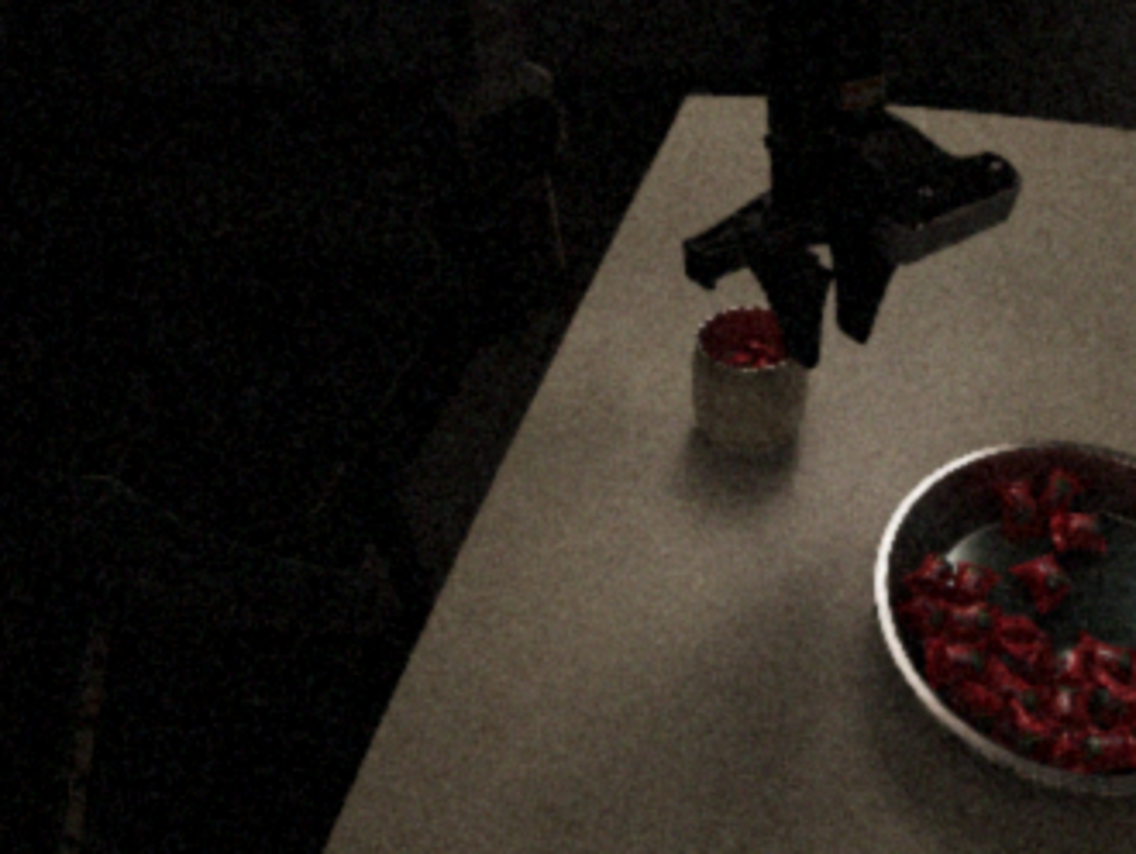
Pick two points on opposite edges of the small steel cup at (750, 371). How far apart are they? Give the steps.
Actual size ≈ 9.4 cm
Edge pixels: (750, 307), (750, 453)
Size in the image = 453 - 307 = 146 px
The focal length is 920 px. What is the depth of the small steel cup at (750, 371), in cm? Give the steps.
Distance from the camera = focal length × actual size / size in the image = 920 × 9.4 / 146 = 59.2 cm
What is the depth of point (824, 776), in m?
0.407
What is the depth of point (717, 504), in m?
0.551
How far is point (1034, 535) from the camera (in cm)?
50.7
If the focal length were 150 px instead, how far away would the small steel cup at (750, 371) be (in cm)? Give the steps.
Distance from the camera = focal length × actual size / size in the image = 150 × 9.4 / 146 = 9.7 cm
